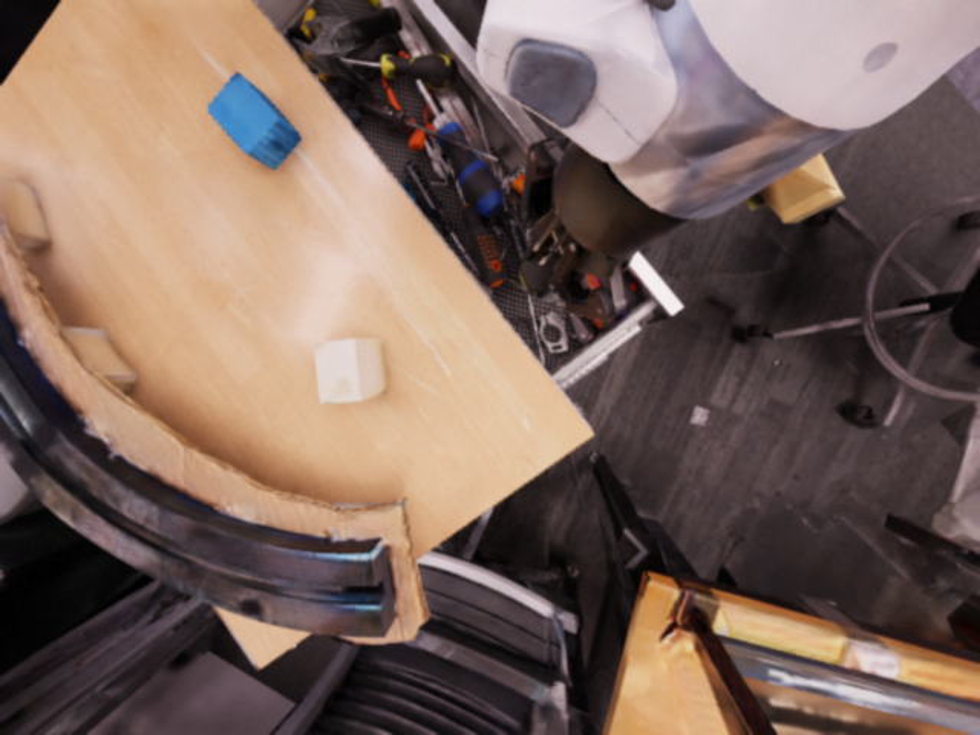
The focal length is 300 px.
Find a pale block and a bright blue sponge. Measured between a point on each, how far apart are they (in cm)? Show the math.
Pale block: pixel (334, 360), depth ≈ 25.8 cm
Bright blue sponge: pixel (268, 130), depth ≈ 27.4 cm
Gap across the image ≈ 21.8 cm
Depth gap = 27.4 - 25.8 = 1.6 cm
Total distance = √(gap across the image² + depth gap²) = √(21.8² + 1.6²) = 21.9 cm
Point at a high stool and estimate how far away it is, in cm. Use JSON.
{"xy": [956, 307], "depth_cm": 56.4}
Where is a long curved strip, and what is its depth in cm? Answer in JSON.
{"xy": [279, 559], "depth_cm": 23.8}
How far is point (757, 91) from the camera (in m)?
0.080
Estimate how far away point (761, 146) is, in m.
0.091
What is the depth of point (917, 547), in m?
1.001
